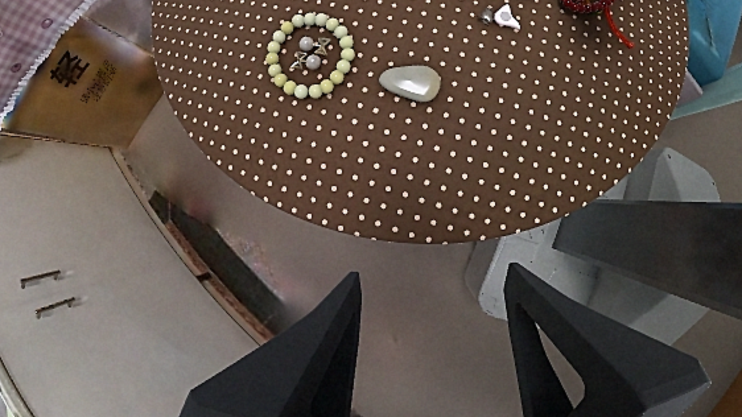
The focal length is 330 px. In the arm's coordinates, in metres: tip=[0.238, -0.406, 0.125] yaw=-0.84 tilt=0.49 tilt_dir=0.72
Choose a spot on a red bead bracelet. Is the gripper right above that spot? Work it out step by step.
Red bead bracelet: at (573, 5)
Going straight down, the gripper lands at: (422, 237)
Gap right in the picture ≈ 0.127 m
Gap up in the picture ≈ 0.182 m
Picture right, in the arm's axes = (cos(yaw), sin(yaw)) = (cos(-0.84), sin(-0.84)) = (0.667, -0.745)
Picture up, in the arm's axes = (-sin(yaw), cos(yaw)) = (0.745, 0.667)
Move = gap right * picture right + gap up * picture up = 0.127 * (0.667, -0.745) + 0.182 * (0.745, 0.667) = (0.220, 0.027) m
Goal = tip + move = (0.238, -0.406) + (0.220, 0.027) = (0.458, -0.379) m
Distance to move = sqrt(0.220^2 + 0.027^2) = 0.222 m
Lined up (within 0.02 m)? 0.222 >= 0.02, so no
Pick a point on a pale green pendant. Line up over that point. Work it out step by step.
Pale green pendant: at (421, 78)
Going straight down, the gripper lands at: (422, 237)
Gap right in the picture ≈ 0.000 m
Gap up in the picture ≈ 0.111 m
Picture right, in the arm's axes = (cos(yaw), sin(yaw)) = (cos(-0.84), sin(-0.84)) = (0.667, -0.745)
Picture up, in the arm's axes = (-sin(yaw), cos(yaw)) = (0.745, 0.667)
Move = gap right * picture right + gap up * picture up = 0.000 * (0.667, -0.745) + 0.111 * (0.745, 0.667) = (0.083, 0.074) m
Goal = tip + move = (0.238, -0.406) + (0.083, 0.074) = (0.321, -0.332) m
Distance to move = sqrt(0.083^2 + 0.074^2) = 0.111 m
Lined up before moving (within 0.02 m)? 0.111 >= 0.02, so no
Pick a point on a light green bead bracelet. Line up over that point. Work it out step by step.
Light green bead bracelet: at (279, 79)
Going straight down, the gripper lands at: (422, 237)
Gap right in the picture ≈ -0.104 m
Gap up in the picture ≈ 0.113 m
Picture right, in the arm's axes = (cos(yaw), sin(yaw)) = (cos(-0.84), sin(-0.84)) = (0.667, -0.745)
Picture up, in the arm's axes = (-sin(yaw), cos(yaw)) = (0.745, 0.667)
Move = gap right * picture right + gap up * picture up = -0.104 * (0.667, -0.745) + 0.113 * (0.745, 0.667) = (0.015, 0.153) m
Goal = tip + move = (0.238, -0.406) + (0.015, 0.153) = (0.253, -0.253) m
Distance to move = sqrt(0.015^2 + 0.153^2) = 0.154 m
Lined up before moving (within 0.02 m)? 0.154 >= 0.02, so no
